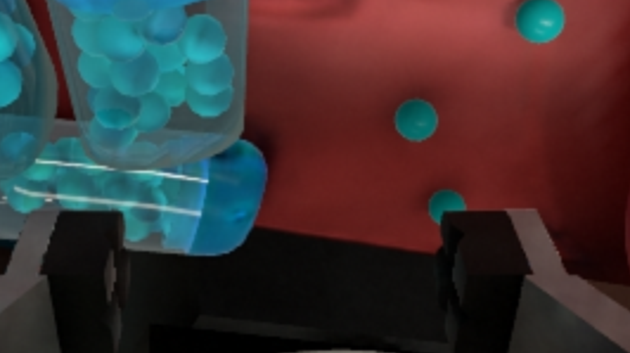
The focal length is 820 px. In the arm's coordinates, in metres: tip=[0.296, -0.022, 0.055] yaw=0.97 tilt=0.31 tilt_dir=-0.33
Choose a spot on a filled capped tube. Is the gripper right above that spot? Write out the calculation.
Filled capped tube: pixel (138, 53)
Where the gripper would land: (255, 4)
Gap right in the picture ~ -0.024 m
Gap up in the picture ~ 0.009 m (measured in the arm's xy plane; from this camera angle, the point appears below the landing spot)
Picture right, in the arm's axes = (cos(yaw), sin(yaw)) = (cos(0.97), sin(0.97)) = (0.565, 0.825)
Picture up, in the arm's axes = (-sin(yaw), cos(yaw)) = (-0.825, 0.565)
Move = gap right * picture right + gap up * picture up = -0.024 * (0.565, 0.825) + 0.009 * (-0.825, 0.565) = (-0.021, -0.015) m
Goal = tip + move = (0.296, -0.022) + (-0.021, -0.015) = (0.275, -0.037) m
Distance to move = sqrt((-0.021)**2 + (-0.015)**2) = 0.026 m
Lined up (within 0.02 m)? 0.026 >= 0.02, so no
